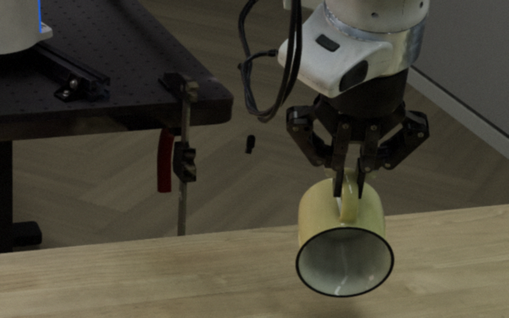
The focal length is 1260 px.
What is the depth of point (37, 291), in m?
1.30
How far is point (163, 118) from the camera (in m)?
1.64
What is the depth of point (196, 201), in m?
3.20
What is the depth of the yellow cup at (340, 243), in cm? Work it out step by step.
Real size ≈ 12.0 cm
Edge pixels: (325, 179), (353, 296)
Size in pixels = √((353 − 325)² + (296 − 179)²) = 120 px
Distance = focal length × real size ÷ size in pixels = 1260 × 12.0 ÷ 120 = 126.0 cm
